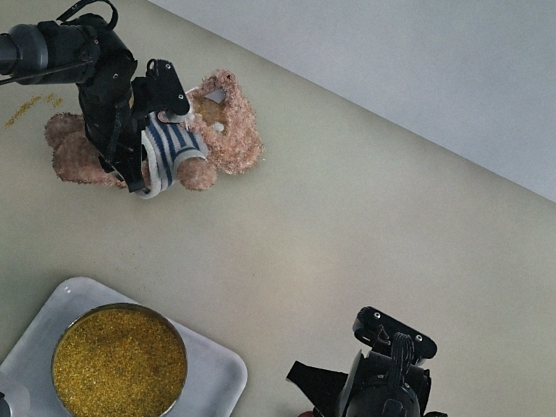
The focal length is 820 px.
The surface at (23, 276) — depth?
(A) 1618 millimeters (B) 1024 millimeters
B
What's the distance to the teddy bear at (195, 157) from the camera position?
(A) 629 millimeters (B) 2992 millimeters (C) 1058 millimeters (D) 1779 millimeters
C
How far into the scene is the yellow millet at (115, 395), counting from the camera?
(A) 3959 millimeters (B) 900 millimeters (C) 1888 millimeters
B
